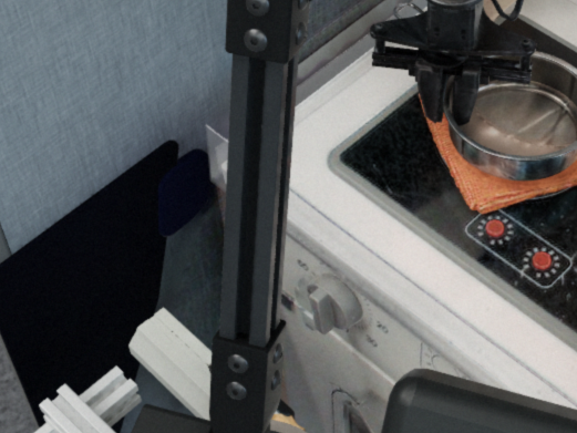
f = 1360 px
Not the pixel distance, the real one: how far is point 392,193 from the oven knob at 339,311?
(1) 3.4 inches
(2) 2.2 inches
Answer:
(1) 3.4 inches
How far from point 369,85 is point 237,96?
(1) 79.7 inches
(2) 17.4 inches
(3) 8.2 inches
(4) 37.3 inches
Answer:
(2) 17.4 inches
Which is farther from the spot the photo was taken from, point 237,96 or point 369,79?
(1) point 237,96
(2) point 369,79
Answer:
(2) point 369,79
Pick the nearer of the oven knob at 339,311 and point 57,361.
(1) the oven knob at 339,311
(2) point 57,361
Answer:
(1) the oven knob at 339,311
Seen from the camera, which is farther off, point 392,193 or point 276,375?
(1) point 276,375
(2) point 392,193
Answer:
(2) point 392,193
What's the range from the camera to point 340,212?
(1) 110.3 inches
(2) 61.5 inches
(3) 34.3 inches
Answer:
(3) 34.3 inches
